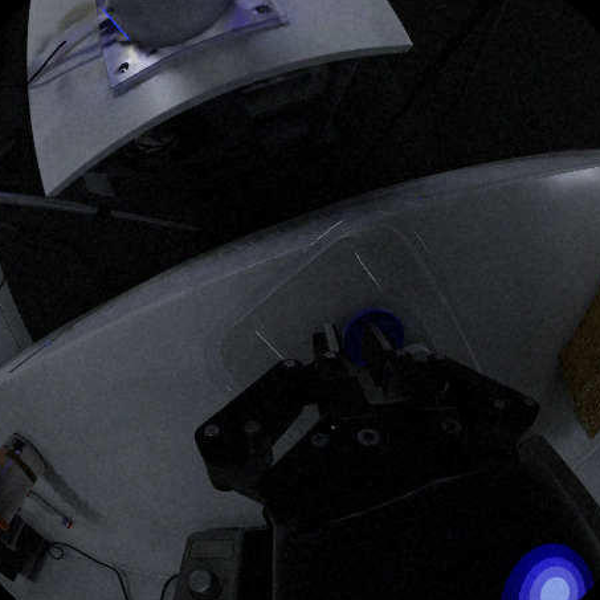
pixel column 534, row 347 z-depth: 19.6cm
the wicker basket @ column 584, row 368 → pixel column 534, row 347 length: 6.1cm
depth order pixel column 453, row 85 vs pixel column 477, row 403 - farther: pixel column 453, row 85
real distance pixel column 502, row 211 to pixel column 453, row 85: 122.2cm
